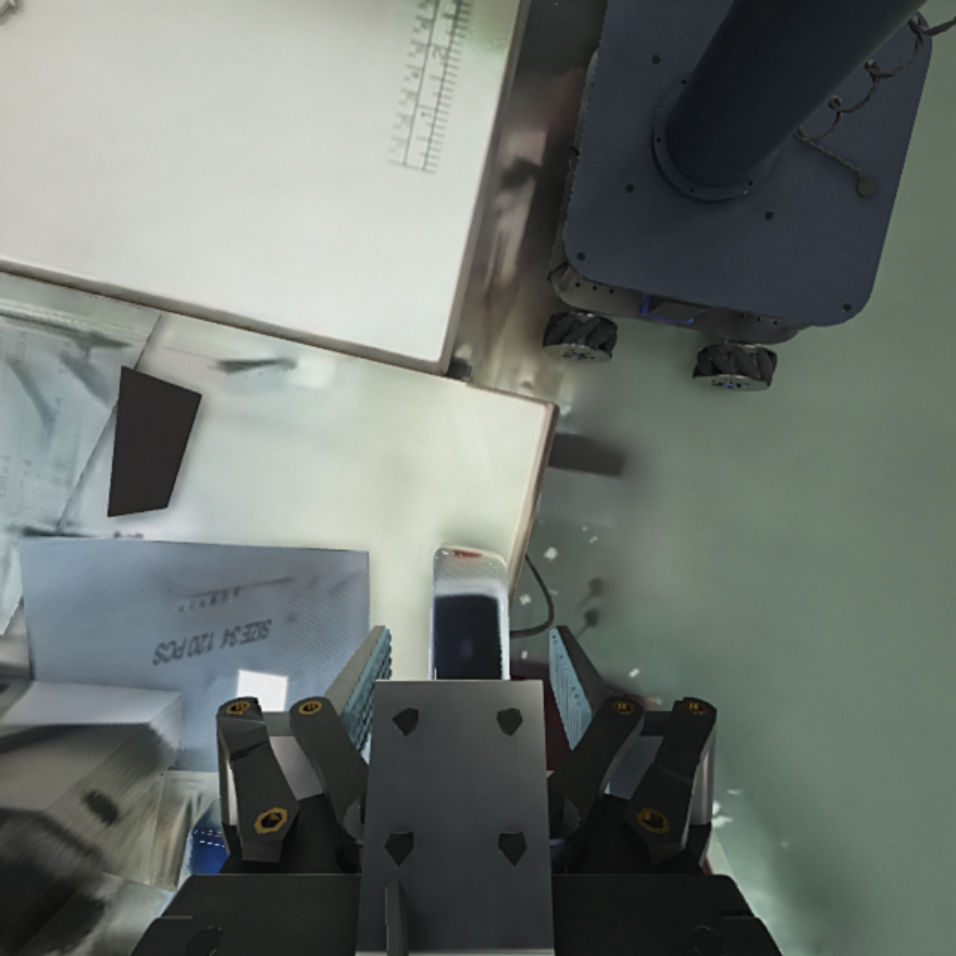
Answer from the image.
> Tell me the along-axis distance from the gripper's tips to the dark card located at (168, 421). Answer in inches. Just the number.
1.2
> Check whether the point at (420, 66) lies right of the TCP. Return a boolean.
false
> Which would be closer to the fingertips, the point at (347, 528) or the power bank located at (463, 601)?
power bank located at (463, 601)
> How far must the end effector travel sideways and vertically to aim directly at the dark card located at (168, 421) (inches)? Just the number. Use signs: + is left and up.
(5.9, 4.0)
> Along the line the hand is pointing, how far ahead of the fingertips does the point at (441, 469) lie (inches)? Just the number.
1.3
> What forward advance puts the fingertips level with the point at (420, 66) (inches)? Just the number.
0.6
